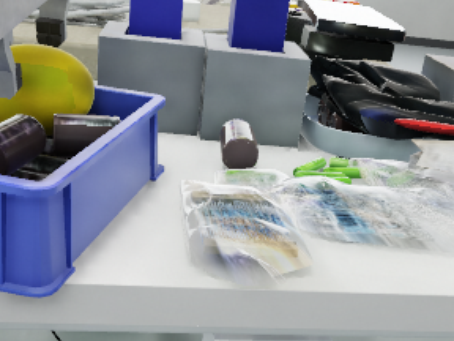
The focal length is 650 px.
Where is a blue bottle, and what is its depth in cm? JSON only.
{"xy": [251, 29], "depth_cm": 56.3}
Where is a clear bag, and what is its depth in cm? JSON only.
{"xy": [369, 221], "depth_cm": 42.0}
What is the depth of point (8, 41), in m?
0.365
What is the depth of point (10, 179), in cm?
30.0
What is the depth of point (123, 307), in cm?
34.3
